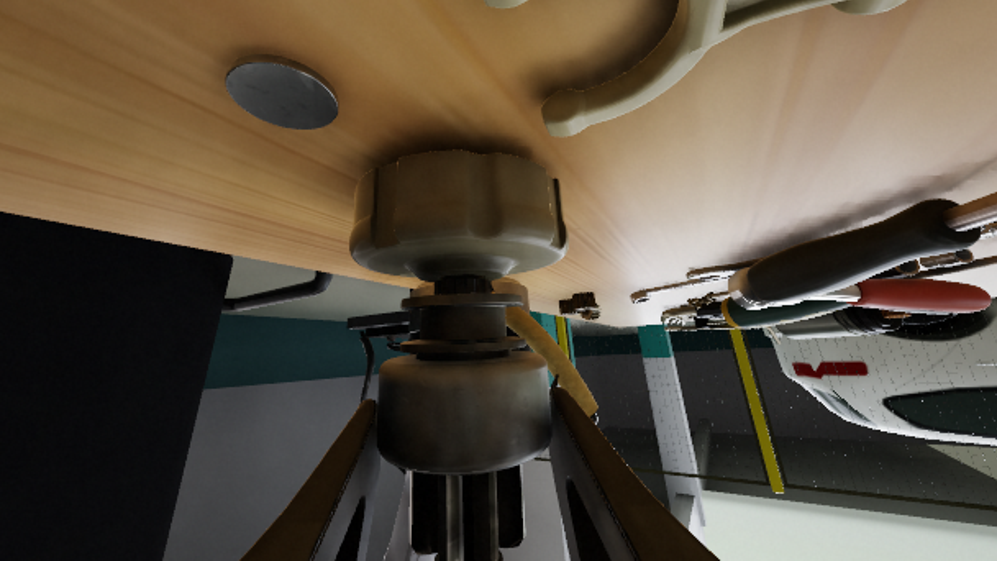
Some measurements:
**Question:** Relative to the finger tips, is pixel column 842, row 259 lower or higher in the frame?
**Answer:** higher

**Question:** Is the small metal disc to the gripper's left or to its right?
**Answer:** left

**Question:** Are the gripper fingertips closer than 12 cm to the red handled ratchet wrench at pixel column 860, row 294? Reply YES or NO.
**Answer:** NO

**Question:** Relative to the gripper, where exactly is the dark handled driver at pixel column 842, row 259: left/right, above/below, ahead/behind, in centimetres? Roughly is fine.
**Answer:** 16 to the right, then 1 up, then 5 forward

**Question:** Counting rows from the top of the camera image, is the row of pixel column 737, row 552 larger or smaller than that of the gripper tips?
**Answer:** larger

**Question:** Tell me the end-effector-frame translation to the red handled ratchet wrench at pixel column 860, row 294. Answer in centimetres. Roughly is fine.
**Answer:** 22 to the right, then 4 down, then 9 forward

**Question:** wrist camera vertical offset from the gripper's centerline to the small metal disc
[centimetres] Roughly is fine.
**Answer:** 8 up

